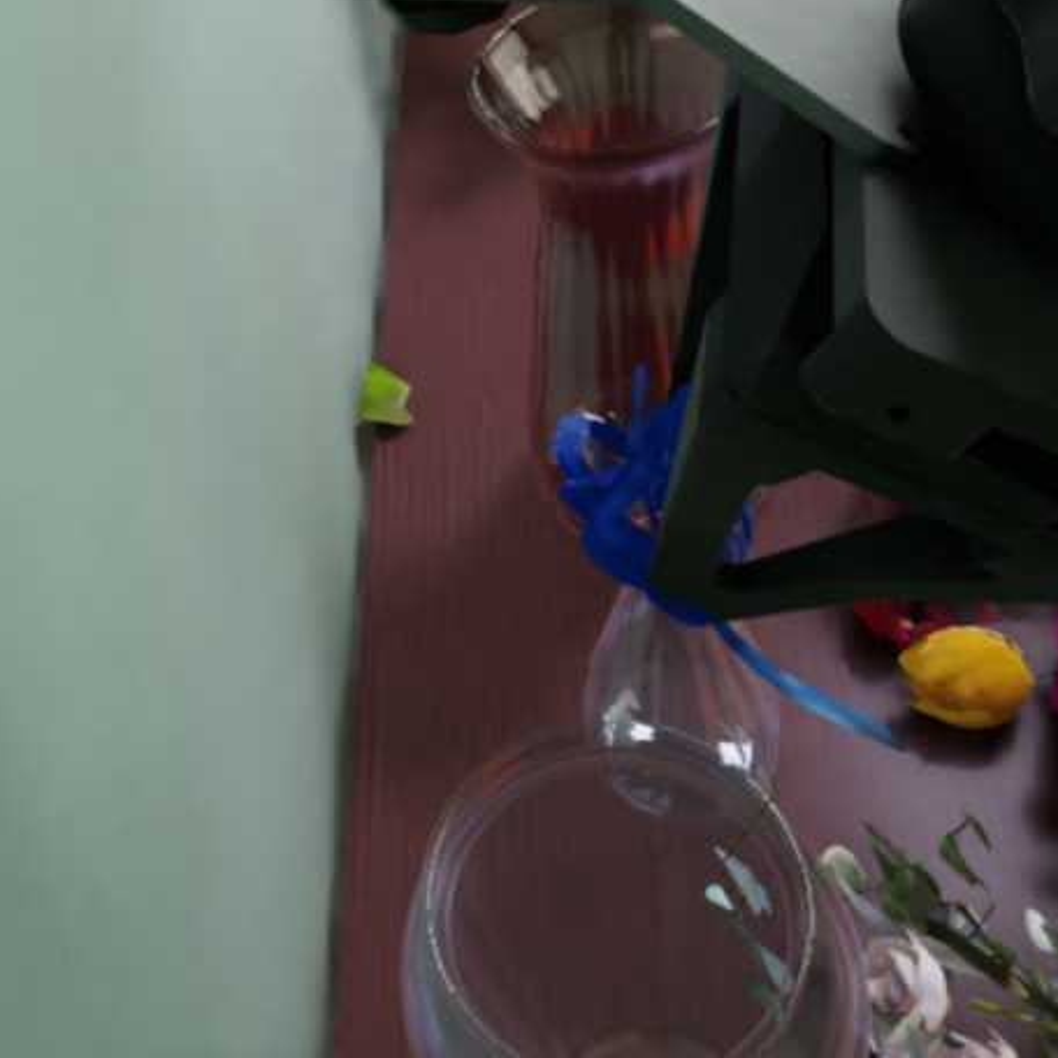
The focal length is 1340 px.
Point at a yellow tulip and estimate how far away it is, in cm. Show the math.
Pixel: (975, 690)
Edge pixels: (928, 714), (1004, 638)
Size in the image = sqrt((1004 - 928)^2 + (714 - 638)^2) = 107 px
Real size: about 3.9 cm
Distance = focal length * real size / size in the image = 1340 * 3.9 / 107 = 48.8 cm
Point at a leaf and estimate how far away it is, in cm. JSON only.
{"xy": [390, 393], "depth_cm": 66.2}
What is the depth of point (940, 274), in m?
0.146
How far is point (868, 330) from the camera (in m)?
0.139
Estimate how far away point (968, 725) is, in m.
0.483
